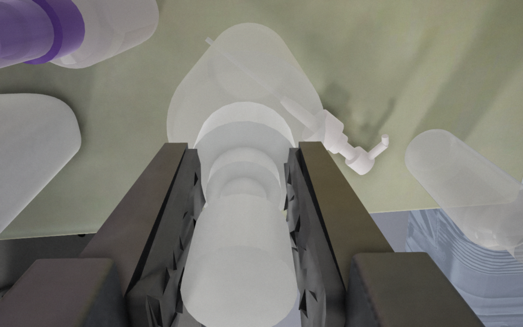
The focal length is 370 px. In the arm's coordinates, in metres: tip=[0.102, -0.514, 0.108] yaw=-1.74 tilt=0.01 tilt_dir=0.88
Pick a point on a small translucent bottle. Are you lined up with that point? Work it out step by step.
Small translucent bottle: at (449, 159)
Going straight down, the gripper lands at: (249, 61)
Error right in the picture ≈ 0.120 m
Error up in the picture ≈ -0.056 m
Picture right, in the arm's axes = (cos(yaw), sin(yaw)) = (cos(-1.74), sin(-1.74)) = (-0.168, -0.986)
Picture up, in the arm's axes = (-sin(yaw), cos(yaw)) = (0.986, -0.168)
Move = error right × picture right + error up × picture up = 0.120 × (-0.168, -0.986) + (-0.056) × (0.986, -0.168) = (-0.075, -0.109) m
Goal = tip + move = (0.102, -0.514) + (-0.075, -0.109) = (0.027, -0.623) m
Length of the move = √((-0.075)² + (-0.109)²) = 0.132 m
Lined up (within 0.02 m)? 0.132 ≥ 0.02, so no
